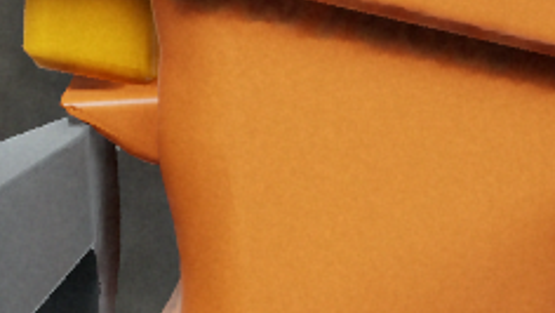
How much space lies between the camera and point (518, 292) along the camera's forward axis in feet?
0.308

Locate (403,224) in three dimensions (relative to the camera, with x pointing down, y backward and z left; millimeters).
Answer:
(5, -92, -10)

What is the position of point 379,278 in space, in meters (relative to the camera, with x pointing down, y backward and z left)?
(0.010, -0.093, -0.008)

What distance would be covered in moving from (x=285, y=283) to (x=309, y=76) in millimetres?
17

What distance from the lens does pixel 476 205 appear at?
3.59 inches

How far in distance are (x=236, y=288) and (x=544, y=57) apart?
0.030m

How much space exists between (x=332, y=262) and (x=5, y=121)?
0.179 feet

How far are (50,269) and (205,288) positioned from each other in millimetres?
18

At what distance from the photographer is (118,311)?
0.468 ft

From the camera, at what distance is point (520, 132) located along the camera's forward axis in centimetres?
8.9

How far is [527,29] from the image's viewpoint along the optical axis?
0.083 m

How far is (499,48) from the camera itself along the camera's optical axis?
87mm

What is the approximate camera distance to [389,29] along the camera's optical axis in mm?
86

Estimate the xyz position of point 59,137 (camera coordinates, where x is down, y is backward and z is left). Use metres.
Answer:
(-0.001, -0.087, 0.016)

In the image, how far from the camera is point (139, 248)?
0.139 m

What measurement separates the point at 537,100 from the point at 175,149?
2.8cm

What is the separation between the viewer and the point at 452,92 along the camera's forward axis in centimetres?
8.8
